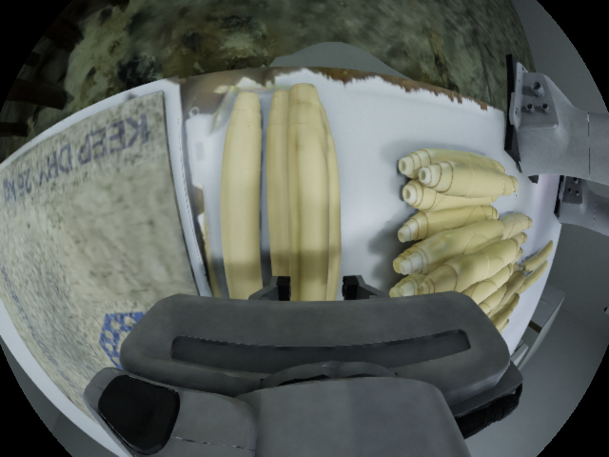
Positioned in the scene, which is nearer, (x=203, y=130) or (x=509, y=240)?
(x=203, y=130)

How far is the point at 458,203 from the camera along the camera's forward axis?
0.206 m

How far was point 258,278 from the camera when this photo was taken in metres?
0.186

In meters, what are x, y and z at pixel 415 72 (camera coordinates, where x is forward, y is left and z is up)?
(1.022, -0.677, 0.951)

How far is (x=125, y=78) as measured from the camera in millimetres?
690

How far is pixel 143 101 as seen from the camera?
0.436ft

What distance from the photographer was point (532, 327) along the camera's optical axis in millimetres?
928

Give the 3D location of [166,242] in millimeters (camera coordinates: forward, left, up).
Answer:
(172, 121, -12)

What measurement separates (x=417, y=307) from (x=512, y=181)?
0.242 metres

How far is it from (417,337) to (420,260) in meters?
0.121

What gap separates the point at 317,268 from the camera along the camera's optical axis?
0.564 feet

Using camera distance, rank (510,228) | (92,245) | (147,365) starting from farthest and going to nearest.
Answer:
(510,228), (92,245), (147,365)

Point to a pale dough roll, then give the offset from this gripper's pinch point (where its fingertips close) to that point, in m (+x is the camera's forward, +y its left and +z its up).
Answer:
(465, 174), offset (-0.009, -0.141, 0.094)

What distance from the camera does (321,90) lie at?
6.79 inches

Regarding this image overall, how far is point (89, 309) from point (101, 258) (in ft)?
0.270

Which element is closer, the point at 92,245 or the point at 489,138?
the point at 92,245

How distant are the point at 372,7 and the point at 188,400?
1.669 metres

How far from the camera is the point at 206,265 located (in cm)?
19.2
